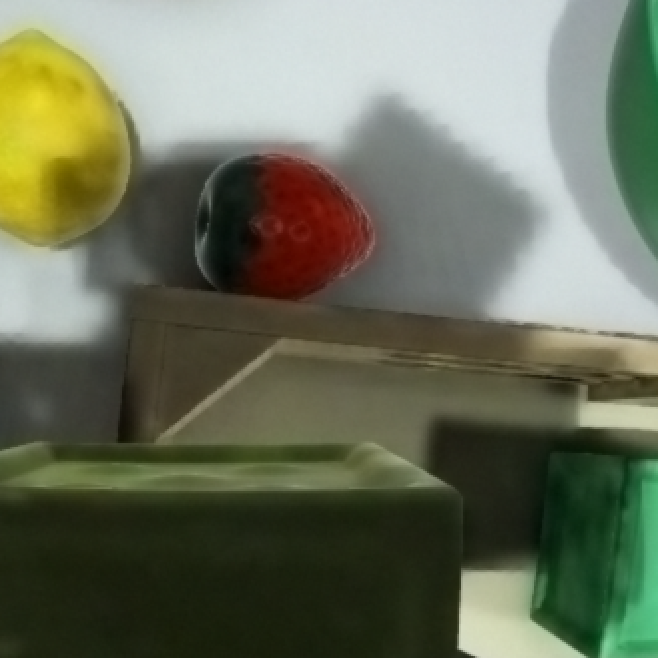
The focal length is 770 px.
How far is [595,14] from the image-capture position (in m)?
0.261

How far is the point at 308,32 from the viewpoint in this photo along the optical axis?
0.809ft

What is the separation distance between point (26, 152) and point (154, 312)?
0.180 feet

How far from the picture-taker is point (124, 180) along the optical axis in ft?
0.686

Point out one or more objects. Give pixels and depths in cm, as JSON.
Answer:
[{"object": "small red fruit", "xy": [264, 248], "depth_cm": 19.5}, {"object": "yellow lemon", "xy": [50, 184], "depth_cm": 18.8}]

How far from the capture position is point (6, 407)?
222mm

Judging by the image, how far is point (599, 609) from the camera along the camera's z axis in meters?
0.185

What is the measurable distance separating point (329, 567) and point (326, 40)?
21.5 cm

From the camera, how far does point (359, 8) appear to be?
0.820 feet

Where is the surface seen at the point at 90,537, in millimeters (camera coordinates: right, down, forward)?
(-21, 18, 64)

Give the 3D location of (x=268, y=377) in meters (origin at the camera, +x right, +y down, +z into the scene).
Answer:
(-0.018, 0.014, 0.226)

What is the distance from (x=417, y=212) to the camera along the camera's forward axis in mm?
243

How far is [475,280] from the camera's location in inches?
9.57

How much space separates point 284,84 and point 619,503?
6.42 inches
